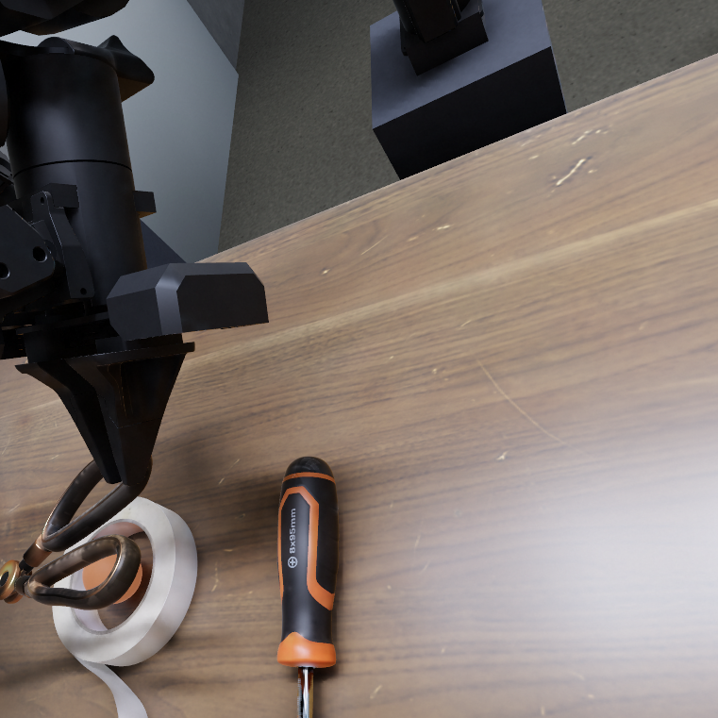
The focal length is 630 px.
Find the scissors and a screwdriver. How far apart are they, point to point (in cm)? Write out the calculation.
Scissors: at (128, 559), depth ≈ 30.6 cm
Screwdriver: at (308, 543), depth ≈ 35.7 cm
Difference across the image ≈ 9.0 cm
Depth difference = 35.7 - 30.6 = 5.1 cm
Total distance = √(difference across the image² + depth difference²) = √(9.0² + 5.1²) = 10.3 cm
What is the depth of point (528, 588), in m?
0.317
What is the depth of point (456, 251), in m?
0.427
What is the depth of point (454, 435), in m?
0.373
